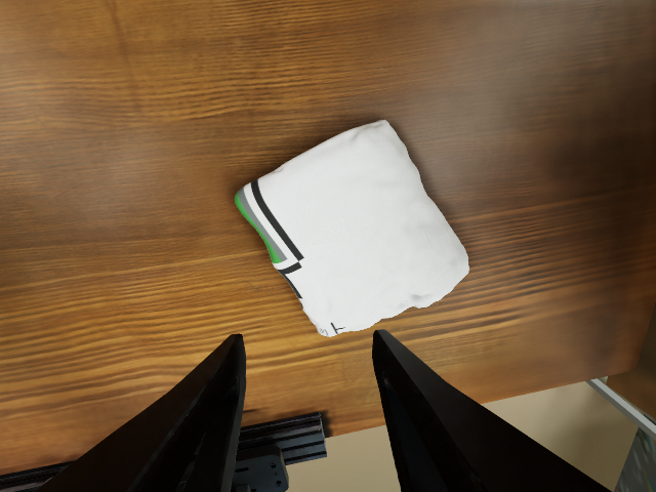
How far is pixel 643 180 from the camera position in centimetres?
29.3

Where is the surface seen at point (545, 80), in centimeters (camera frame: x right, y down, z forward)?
(18.9, -14.4, 24.7)

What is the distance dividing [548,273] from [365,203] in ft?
0.806

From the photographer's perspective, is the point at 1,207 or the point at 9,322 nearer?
the point at 1,207

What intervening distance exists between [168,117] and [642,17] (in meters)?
0.398

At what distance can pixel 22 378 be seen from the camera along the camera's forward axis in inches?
11.67

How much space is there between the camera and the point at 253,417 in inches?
13.91

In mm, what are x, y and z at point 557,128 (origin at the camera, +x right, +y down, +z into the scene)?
(212, -109, 263)

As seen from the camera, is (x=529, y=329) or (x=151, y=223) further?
(x=529, y=329)

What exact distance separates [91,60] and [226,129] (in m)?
0.100

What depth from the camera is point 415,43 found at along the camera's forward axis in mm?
226

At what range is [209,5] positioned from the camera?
203 millimetres

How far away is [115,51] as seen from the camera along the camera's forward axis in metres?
0.206

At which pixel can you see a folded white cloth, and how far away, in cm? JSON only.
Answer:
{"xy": [368, 247], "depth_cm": 24.4}

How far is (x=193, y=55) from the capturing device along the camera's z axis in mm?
213

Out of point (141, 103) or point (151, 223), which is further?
point (151, 223)

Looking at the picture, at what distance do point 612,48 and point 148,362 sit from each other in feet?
1.740

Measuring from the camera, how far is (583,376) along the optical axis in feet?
1.296
